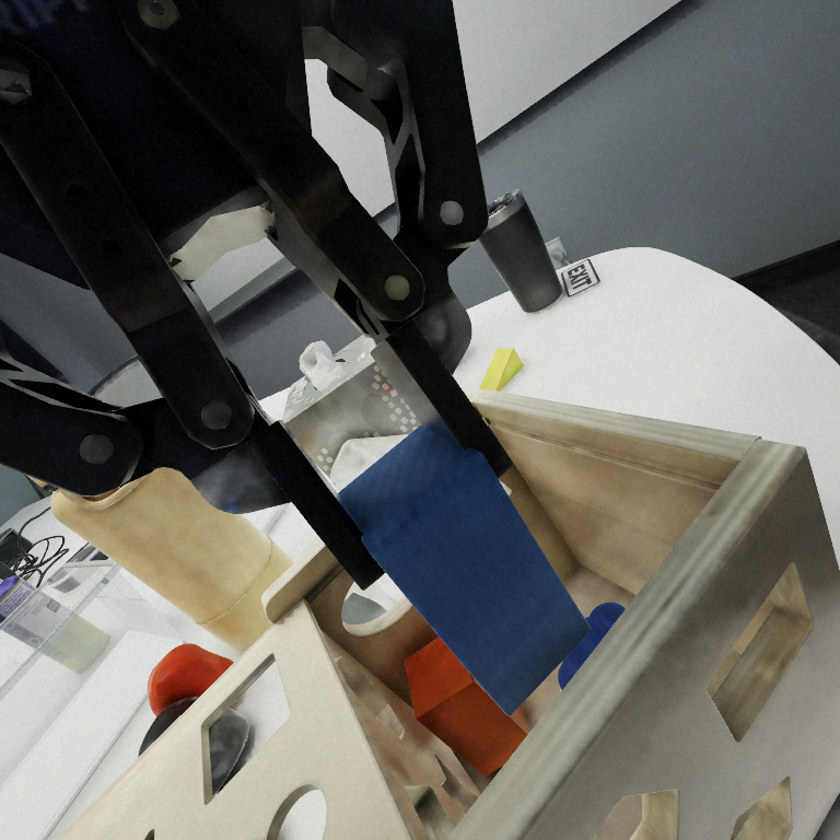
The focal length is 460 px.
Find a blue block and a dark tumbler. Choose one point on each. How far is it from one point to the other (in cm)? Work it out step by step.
Blue block: at (487, 596), depth ≈ 9.9 cm
Dark tumbler: at (513, 249), depth ≈ 56.9 cm
Difference across the image ≈ 26.8 cm
Depth difference = 56.9 − 9.9 = 47.0 cm
Total distance = √(difference across the image² + depth difference²) = √(26.8² + 47.0²) = 54.1 cm
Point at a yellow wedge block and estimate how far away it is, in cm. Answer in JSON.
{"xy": [503, 373], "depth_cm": 51.3}
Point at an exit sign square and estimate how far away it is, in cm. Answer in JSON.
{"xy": [579, 283], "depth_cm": 60.7}
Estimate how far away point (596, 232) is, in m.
1.57
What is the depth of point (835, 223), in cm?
133.6
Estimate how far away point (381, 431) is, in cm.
44.2
